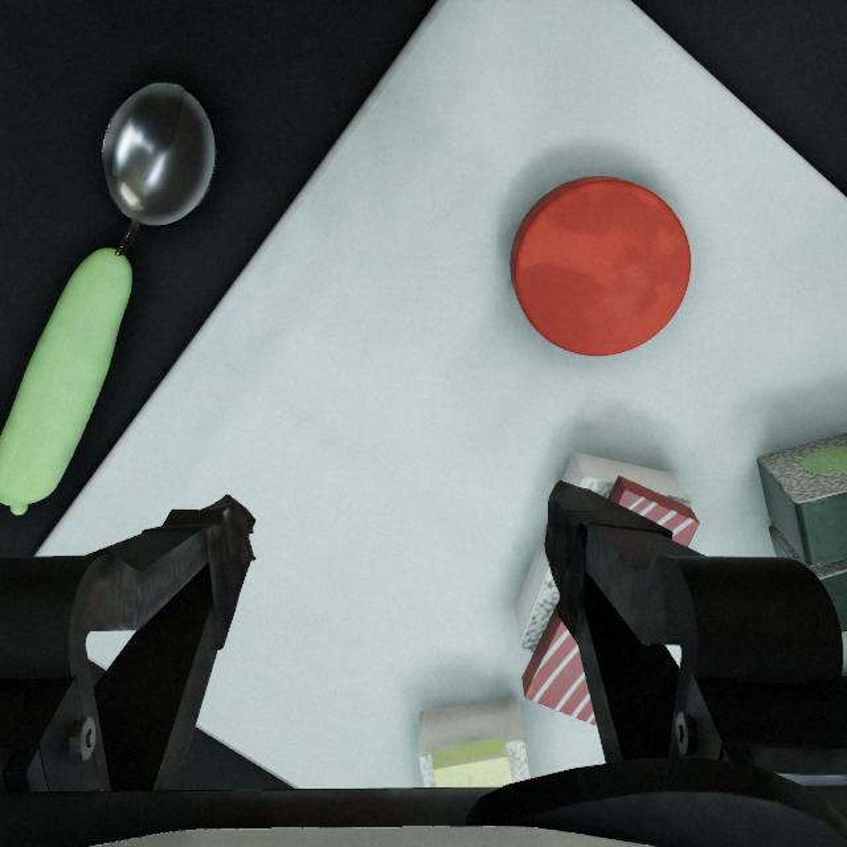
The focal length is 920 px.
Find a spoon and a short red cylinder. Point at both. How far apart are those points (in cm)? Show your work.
Spoon: at (37, 445), depth ≈ 28.4 cm
Short red cylinder: at (618, 291), depth ≈ 26.4 cm
Gap across the image ≈ 18.0 cm
Depth gap = 28.4 − 26.4 = 2.0 cm
Total distance = √(gap across the image² + depth gap²) = √(18.0² + 2.0²) = 18.1 cm
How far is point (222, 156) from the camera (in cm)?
27.6
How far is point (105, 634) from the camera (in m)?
0.323
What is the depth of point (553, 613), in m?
0.291
